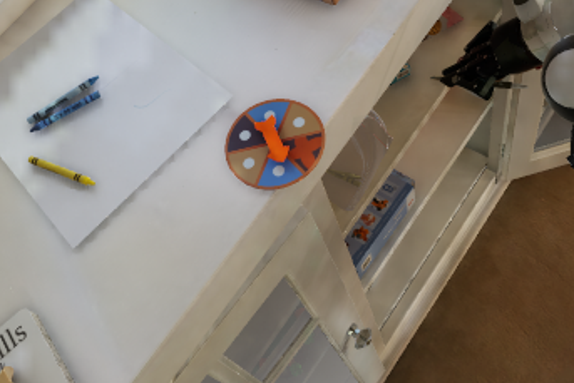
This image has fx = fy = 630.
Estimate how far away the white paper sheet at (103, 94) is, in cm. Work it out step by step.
Real span ≈ 21.5 cm
Opposite edges: (14, 173), (163, 42)
Span in the image = sqrt((163 - 14)^2 + (173 - 42)^2) = 198 px
Depth = focal length * real span / span in the image = 630 * 21.5 / 198 = 68.4 cm
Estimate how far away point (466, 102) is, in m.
1.309
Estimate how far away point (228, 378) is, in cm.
71.2
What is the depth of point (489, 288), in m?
1.485
